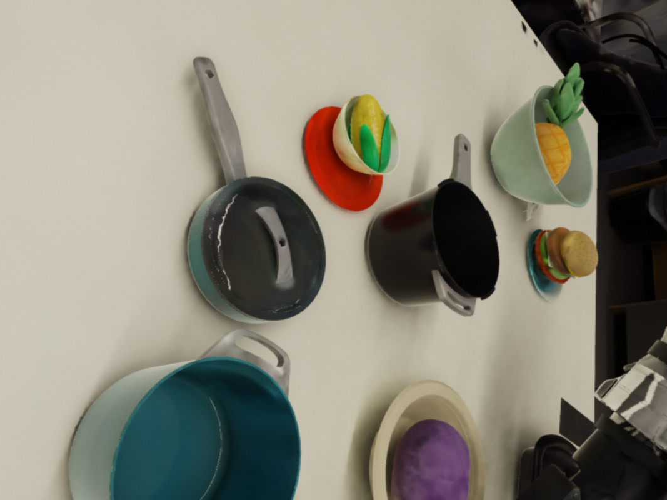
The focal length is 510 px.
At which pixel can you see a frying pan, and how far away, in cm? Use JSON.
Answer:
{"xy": [220, 105], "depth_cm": 39.2}

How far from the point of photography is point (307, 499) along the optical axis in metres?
0.406

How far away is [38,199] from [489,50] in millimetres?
689

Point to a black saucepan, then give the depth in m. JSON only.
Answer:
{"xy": [424, 264], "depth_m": 0.455}

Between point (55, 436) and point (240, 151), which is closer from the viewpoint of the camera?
point (55, 436)

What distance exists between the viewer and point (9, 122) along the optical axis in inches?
12.42

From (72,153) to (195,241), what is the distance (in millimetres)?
98

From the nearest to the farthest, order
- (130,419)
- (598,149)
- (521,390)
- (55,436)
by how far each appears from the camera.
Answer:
(130,419) → (55,436) → (521,390) → (598,149)

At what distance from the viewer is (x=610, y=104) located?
194.5 cm

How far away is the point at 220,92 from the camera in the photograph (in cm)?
39.5

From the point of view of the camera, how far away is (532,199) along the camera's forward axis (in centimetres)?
68.4

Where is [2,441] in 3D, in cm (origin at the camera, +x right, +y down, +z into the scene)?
(-18.2, 10.5, 28.1)

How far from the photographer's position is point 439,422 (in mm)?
464

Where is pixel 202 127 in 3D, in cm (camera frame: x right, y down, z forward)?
(-10.5, -9.8, 40.9)

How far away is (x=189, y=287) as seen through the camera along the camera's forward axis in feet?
1.228

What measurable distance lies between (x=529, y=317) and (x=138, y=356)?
0.543 meters

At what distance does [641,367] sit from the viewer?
0.444 metres

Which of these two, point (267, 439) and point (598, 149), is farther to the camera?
point (598, 149)

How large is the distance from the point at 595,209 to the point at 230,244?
32.28 inches
